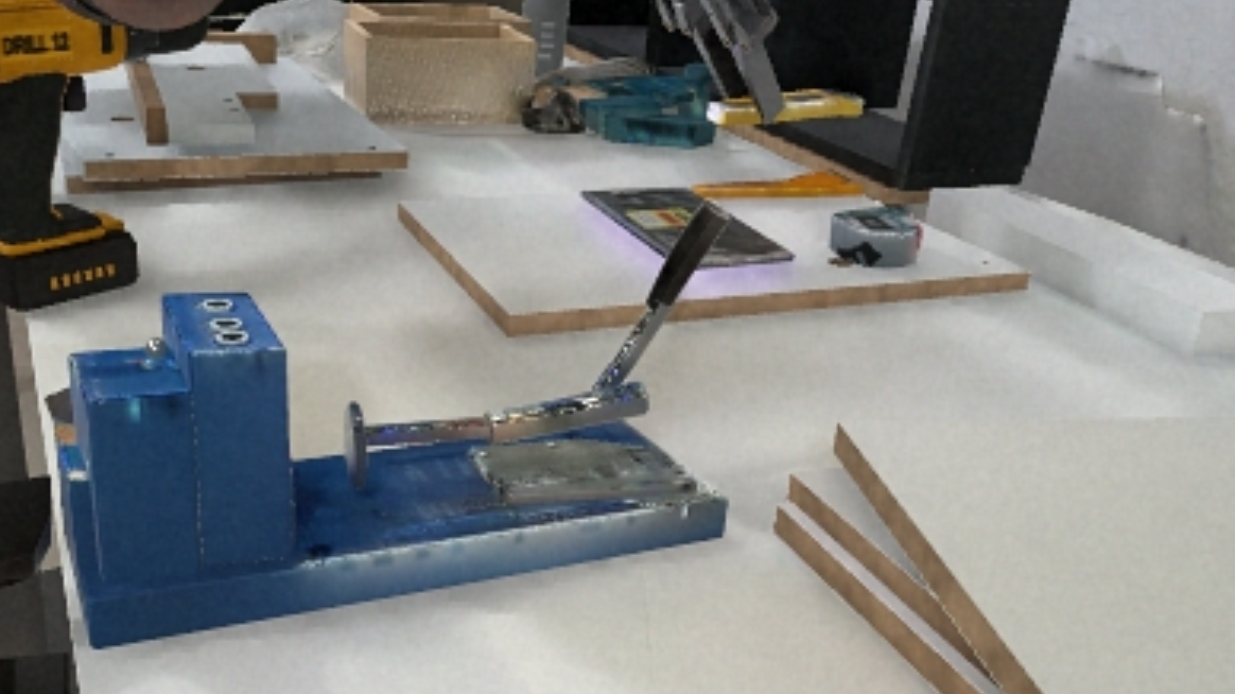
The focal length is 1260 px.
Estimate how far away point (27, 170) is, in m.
0.693
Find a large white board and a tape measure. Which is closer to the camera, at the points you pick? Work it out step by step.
Large white board: pixel (1112, 612), depth ≈ 43.9 cm
Tape measure: pixel (860, 233), depth ≈ 86.5 cm
Comparison: 43.9 < 86.5
Closer to the camera: large white board
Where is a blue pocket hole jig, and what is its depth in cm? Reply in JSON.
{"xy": [208, 421], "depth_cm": 43.8}
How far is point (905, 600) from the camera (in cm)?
49.2
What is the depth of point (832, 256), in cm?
89.3
